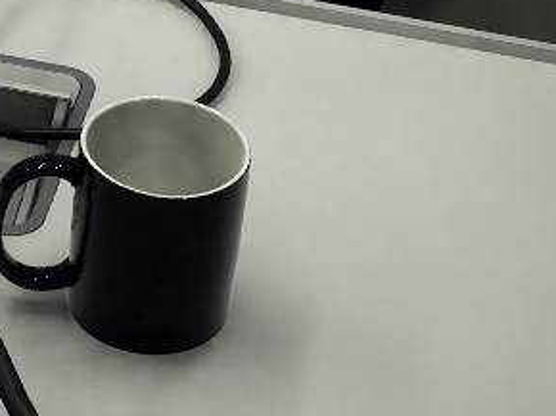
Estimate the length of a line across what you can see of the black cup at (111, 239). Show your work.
True size ≈ 11.8 cm
Edges: (96, 338), (135, 98)
Size in pixels = √((135 - 96)² + (338 - 98)²) = 243 px
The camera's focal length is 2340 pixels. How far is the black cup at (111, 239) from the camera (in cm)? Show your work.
Distance from the camera = focal length × true size / size in pixels = 2340 × 11.8 / 243 = 113.6 cm
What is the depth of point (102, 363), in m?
1.121
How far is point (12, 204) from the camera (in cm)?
127.8
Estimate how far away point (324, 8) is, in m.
1.388
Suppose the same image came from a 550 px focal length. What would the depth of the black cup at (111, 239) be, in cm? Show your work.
Distance from the camera = focal length × true size / size in pixels = 550 × 11.8 / 243 = 26.7 cm
